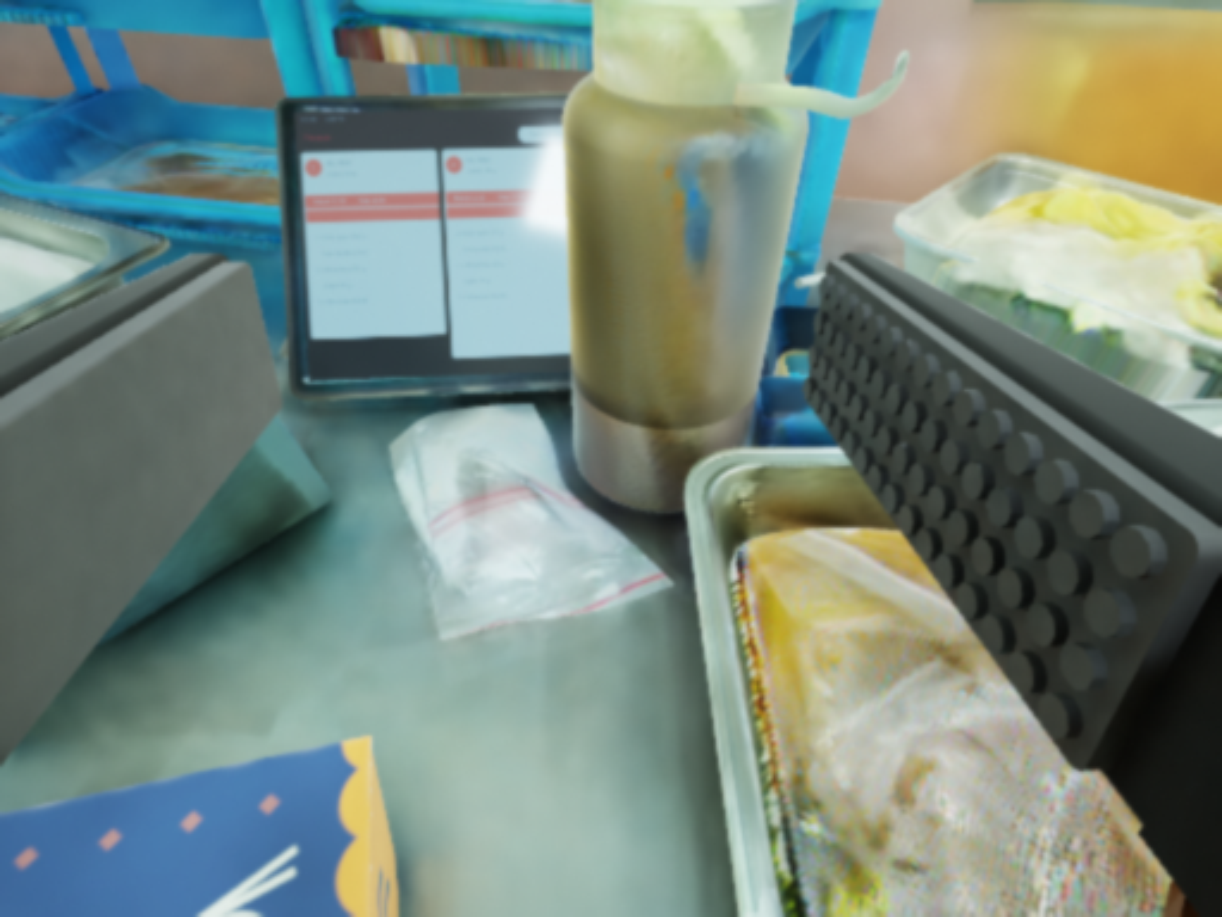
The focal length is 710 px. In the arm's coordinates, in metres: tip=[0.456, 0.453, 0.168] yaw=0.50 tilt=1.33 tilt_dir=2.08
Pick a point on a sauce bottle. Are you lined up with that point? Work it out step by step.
Sauce bottle: pixel (719, 208)
Going straight down, the gripper lands at: (576, 801)
Error right in the picture ~ 0.053 m
Error up in the picture ~ 0.127 m
Picture right, in the arm's axes = (cos(yaw), sin(yaw)) = (cos(0.50), sin(0.50)) = (0.878, 0.479)
Picture up, in the arm's axes = (-sin(yaw), cos(yaw)) = (-0.479, 0.878)
Move = error right * picture right + error up * picture up = 0.053 * (0.878, 0.479) + 0.127 * (-0.479, 0.878) = (-0.014, 0.137) m
New position = tip + move = (0.456, 0.453) + (-0.014, 0.137) = (0.442, 0.590) m
Distance to move = sqrt((-0.014)**2 + 0.137**2) = 0.138 m
Lined up (within 0.02 m)? 0.138 >= 0.02, so no
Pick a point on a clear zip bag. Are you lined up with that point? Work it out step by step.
Clear zip bag: pixel (488, 562)
Going straight down, the gripper lands at: (576, 801)
Error right in the picture ~ -0.035 m
Error up in the picture ~ 0.099 m
Picture right, in the arm's axes = (cos(yaw), sin(yaw)) = (cos(0.50), sin(0.50)) = (0.878, 0.479)
Picture up, in the arm's axes = (-sin(yaw), cos(yaw)) = (-0.479, 0.878)
Move = error right * picture right + error up * picture up = -0.035 * (0.878, 0.479) + 0.099 * (-0.479, 0.878) = (-0.078, 0.070) m
New position = tip + move = (0.456, 0.453) + (-0.078, 0.070) = (0.378, 0.523) m
Distance to move = sqrt((-0.078)**2 + 0.070**2) = 0.105 m
Lined up (within 0.02 m)? 0.105 >= 0.02, so no
